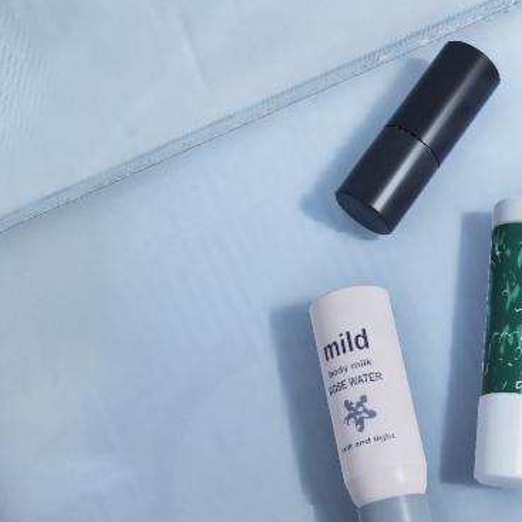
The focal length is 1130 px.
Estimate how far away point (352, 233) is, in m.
0.293
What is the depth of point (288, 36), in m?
0.274
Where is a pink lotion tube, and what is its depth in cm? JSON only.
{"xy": [360, 349], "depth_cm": 26.3}
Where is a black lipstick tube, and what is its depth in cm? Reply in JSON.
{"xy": [397, 187], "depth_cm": 27.8}
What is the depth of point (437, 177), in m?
0.296
